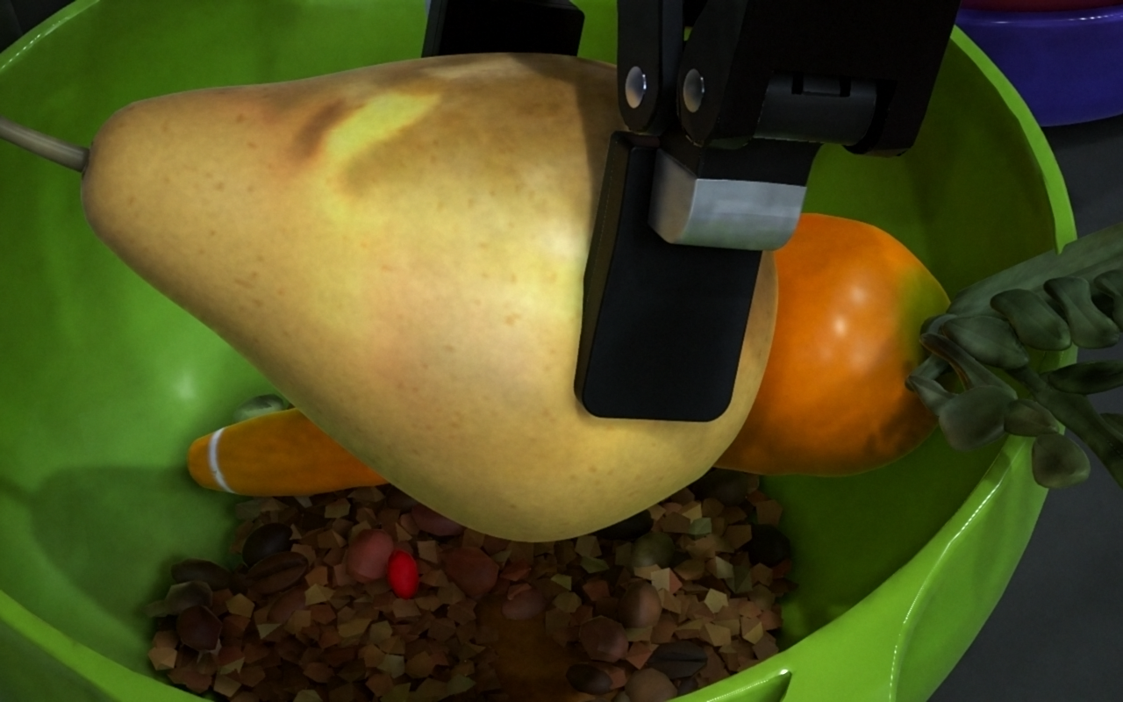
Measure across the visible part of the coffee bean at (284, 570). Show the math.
Real size ≈ 1.1 cm
Edge pixels: (251, 583), (308, 561)
Apparent size = √((308 − 251)² + (583 − 561)²) = 61 px
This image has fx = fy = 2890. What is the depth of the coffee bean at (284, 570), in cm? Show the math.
Depth = focal length × real size ÷ apparent size = 2890 × 1.1 ÷ 61 = 52.1 cm
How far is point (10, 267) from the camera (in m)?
0.494
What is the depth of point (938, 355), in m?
0.421
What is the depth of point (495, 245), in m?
0.368
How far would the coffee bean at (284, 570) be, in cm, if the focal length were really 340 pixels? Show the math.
Depth = focal length × real size ÷ apparent size = 340 × 1.1 ÷ 61 = 6.1 cm
